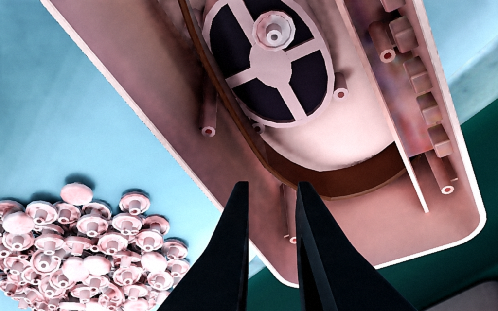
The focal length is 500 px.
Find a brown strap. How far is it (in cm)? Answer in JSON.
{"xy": [361, 180], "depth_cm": 23.7}
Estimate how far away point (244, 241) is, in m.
0.11
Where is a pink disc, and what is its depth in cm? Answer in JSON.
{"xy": [174, 250], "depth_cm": 28.8}
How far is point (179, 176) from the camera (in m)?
0.26
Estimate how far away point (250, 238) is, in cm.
19.6
